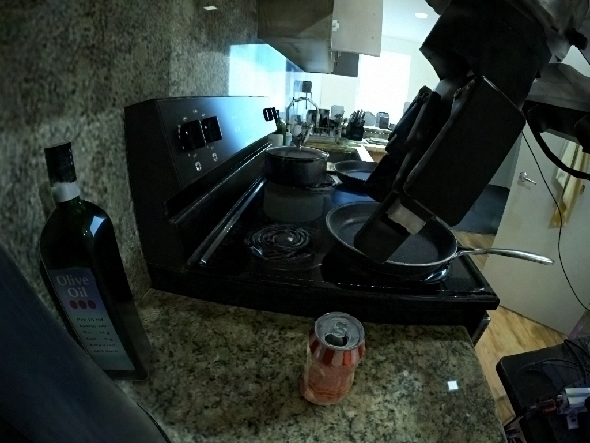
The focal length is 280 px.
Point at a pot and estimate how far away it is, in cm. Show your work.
Location: (273, 172)
Opposite edges: (264, 168), (326, 171)
Span in the image = sqrt((326 - 264)**2 + (171 - 168)**2) = 62 px
Actual span ~ 19.9 cm
Depth = focal length * actual span / span in the image = 280 * 19.9 / 62 = 89.9 cm
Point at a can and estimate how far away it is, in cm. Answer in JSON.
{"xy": [331, 365], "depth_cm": 24.7}
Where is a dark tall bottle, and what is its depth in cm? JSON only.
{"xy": [108, 323], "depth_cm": 24.3}
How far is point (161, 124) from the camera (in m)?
0.346
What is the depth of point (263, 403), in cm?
29.7
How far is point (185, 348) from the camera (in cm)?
36.3
